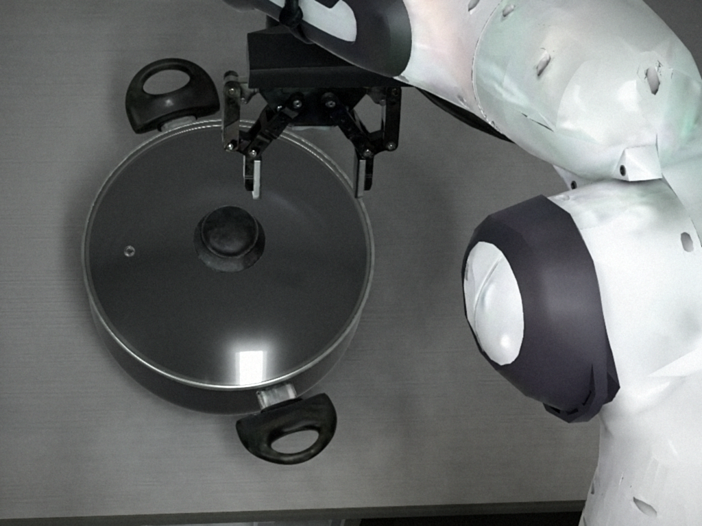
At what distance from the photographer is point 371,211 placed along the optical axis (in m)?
1.829

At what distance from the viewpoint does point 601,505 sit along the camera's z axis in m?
1.097

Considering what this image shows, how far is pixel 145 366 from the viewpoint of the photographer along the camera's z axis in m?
1.646

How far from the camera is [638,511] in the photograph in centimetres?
106.9

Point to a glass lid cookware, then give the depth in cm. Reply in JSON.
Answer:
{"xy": [245, 320], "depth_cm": 164.3}

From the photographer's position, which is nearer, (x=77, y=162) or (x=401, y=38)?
(x=401, y=38)

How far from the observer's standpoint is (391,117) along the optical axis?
1543mm

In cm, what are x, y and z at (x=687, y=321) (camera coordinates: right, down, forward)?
(17.9, 3.1, 105.7)

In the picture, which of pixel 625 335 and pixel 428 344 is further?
pixel 428 344

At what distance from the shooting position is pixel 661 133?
108.0cm

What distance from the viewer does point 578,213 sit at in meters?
1.055

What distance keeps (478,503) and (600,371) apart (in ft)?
2.319

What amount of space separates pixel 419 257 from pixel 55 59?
38.9 cm

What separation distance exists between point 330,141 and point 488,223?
0.796m

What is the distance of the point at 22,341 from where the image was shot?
5.755 feet

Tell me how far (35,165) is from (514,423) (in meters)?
0.494

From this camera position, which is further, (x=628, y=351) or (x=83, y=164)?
(x=83, y=164)

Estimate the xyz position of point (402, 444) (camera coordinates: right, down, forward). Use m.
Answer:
(0.045, 0.159, 1.746)
